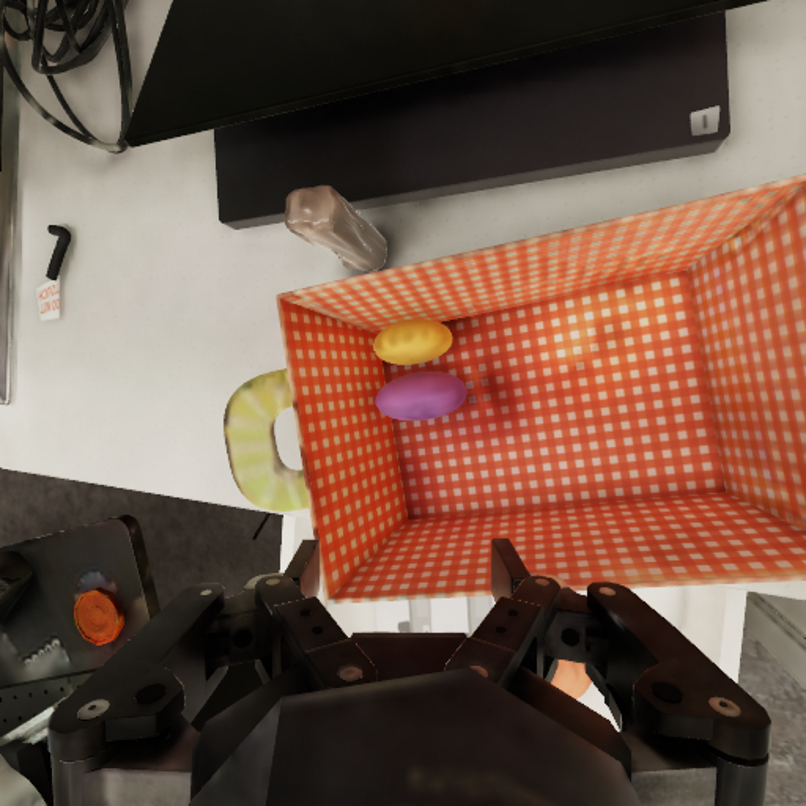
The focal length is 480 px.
how much do we shift the wrist sideways to center the fingers on the plastic package @ <359, 249>
Use a full sentence. -> The TCP must translate sideways to align with the plastic package @ <359, 249>, by 2.9 cm left.
Based on the wrist camera, what up or down move of the end effector aligns it with the plush plum @ <432, 403>? Use a full sentence. -> In the wrist view, the vertical jog that puts the tool tip in line with the plush plum @ <432, 403> is 5.6 cm up.
Estimate the sideways and vertical offset of the paper tag @ <49, 307> from the gripper's line of sight. Use a full sentence. -> For a straight-on approach to the paper tag @ <49, 307>, shift the end effector 33.0 cm left and 13.3 cm up.
Compute the distance along the gripper's forward axis from the finger tips to the plush lemon @ <402, 348>. Use a full sentence. -> Along the tool axis, the plush lemon @ <402, 348> sits beyond the tool tip by 11.4 cm.
How much reach is still needed along the approach axis to get level with the black bent rod @ <63, 233>? Use a full sentence. -> Along the gripper's pointing direction, the black bent rod @ <63, 233> lies ahead of the fingertips by 24.6 cm.
Determine the lateral and vertical displacement of the end effector required to align it with the plush lemon @ <402, 348> in the gripper's frame. Use a full sentence. -> Centering the claw on the plush lemon @ <402, 348> means moving it 0.2 cm left and 9.0 cm up.
